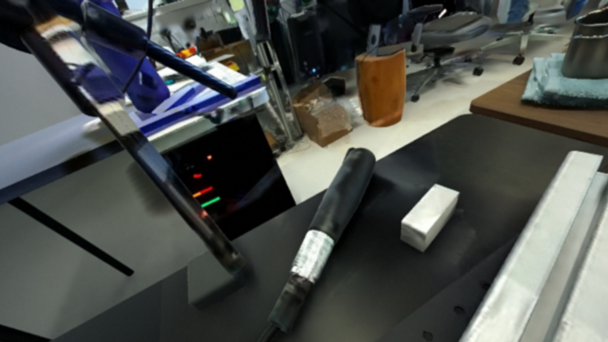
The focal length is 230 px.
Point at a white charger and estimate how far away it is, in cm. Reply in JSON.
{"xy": [435, 204], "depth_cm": 18.2}
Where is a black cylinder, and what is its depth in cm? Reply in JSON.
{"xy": [355, 173], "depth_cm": 22.5}
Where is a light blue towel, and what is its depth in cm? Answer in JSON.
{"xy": [590, 91], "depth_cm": 29.3}
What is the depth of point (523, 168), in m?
0.220
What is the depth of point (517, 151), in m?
0.238
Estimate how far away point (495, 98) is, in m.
0.381
